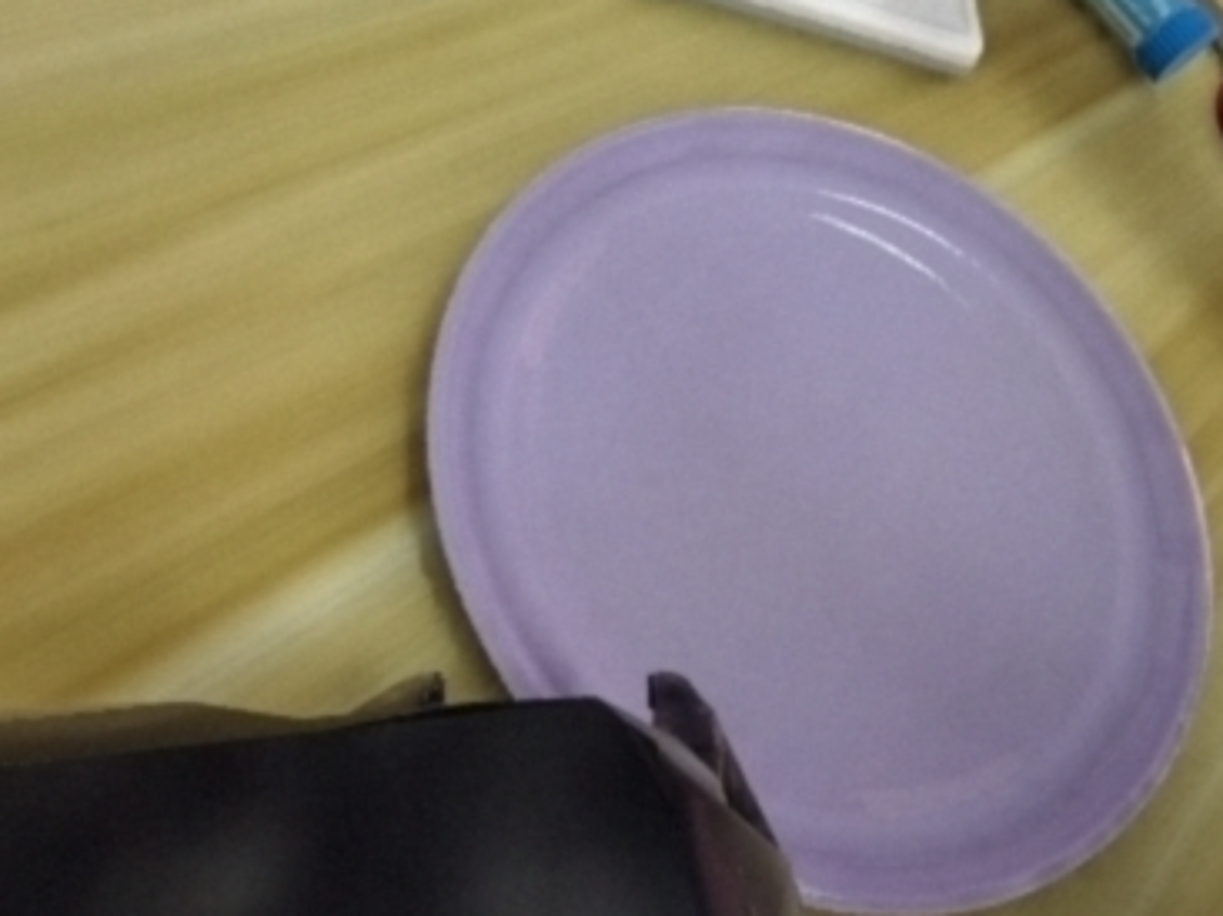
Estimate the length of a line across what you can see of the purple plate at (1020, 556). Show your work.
True span ~ 19.4 cm
Opposite edges: (478, 246), (1178, 751)
Span in pixels = sqrt((1178 - 478)**2 + (751 - 246)**2) = 863 px
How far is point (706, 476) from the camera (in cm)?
19.9
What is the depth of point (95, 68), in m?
0.200
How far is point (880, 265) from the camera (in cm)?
24.3
